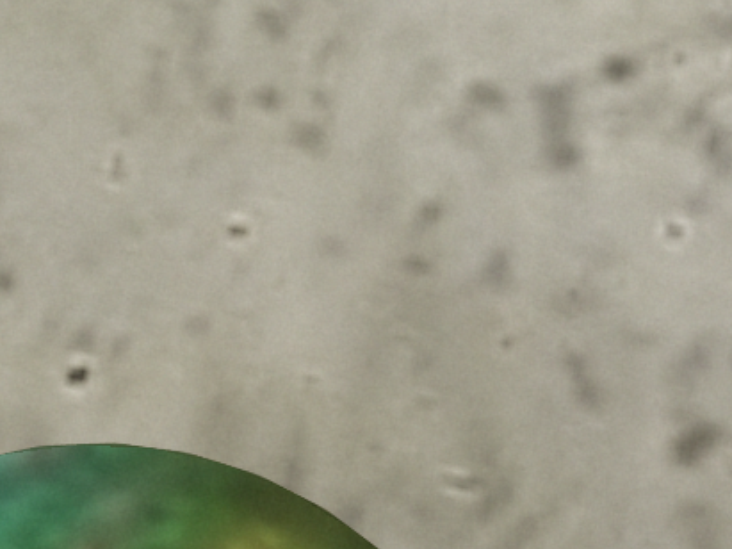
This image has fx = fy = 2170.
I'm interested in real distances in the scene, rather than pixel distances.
[INFO] d(pixel (725, 93), pixel (665, 286)): 2.2 centimeters
[INFO] sensor-to-pixel (665, 286) distance: 23.3 centimeters
[INFO] est. distance pixel (132, 286) to pixel (504, 211): 4.0 centimeters
[INFO] pixel (633, 15) distance from lens: 24.0 centimeters
[INFO] measured depth of pixel (681, 407): 23.0 centimeters
